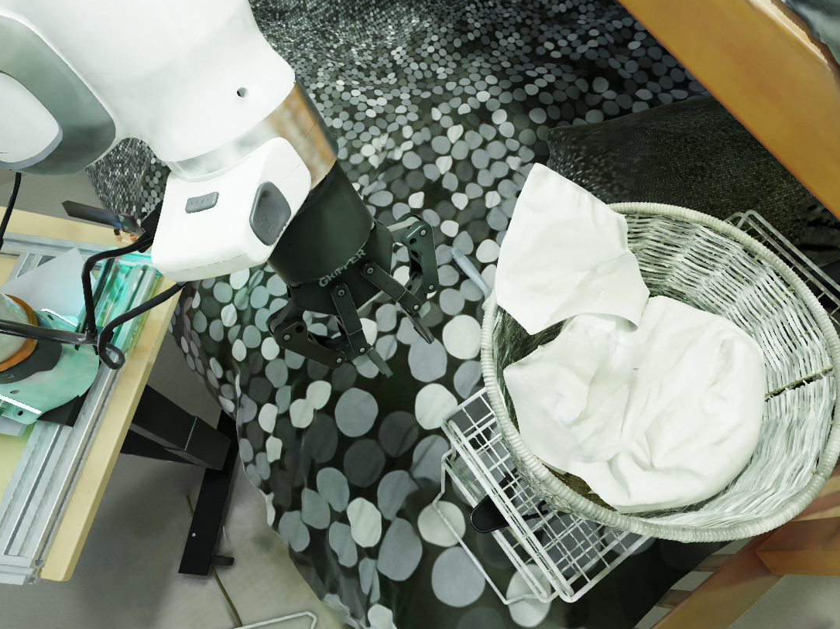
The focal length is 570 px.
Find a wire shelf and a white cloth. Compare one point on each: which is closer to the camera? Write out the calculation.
Wire shelf: pixel (450, 435), depth ≈ 68.0 cm
White cloth: pixel (639, 418), depth ≈ 49.7 cm
Comparison: 49.7 < 68.0
Answer: white cloth
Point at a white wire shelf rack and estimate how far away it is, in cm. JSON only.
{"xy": [496, 532], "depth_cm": 79.2}
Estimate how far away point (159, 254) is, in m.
0.290
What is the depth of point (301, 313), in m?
0.397
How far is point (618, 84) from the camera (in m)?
1.374
